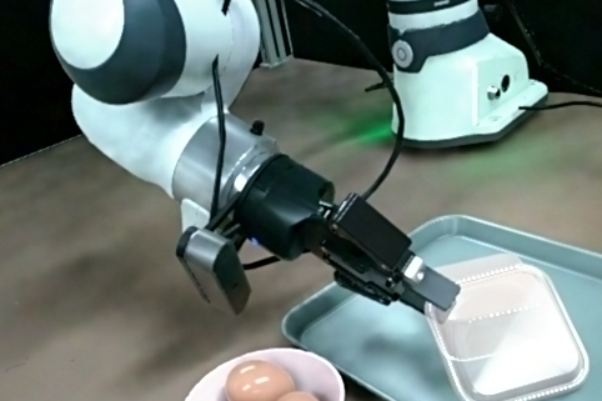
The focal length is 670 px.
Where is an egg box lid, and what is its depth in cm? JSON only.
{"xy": [523, 349], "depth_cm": 48.4}
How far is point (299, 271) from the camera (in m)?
0.712
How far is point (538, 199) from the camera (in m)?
0.742
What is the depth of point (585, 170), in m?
0.777
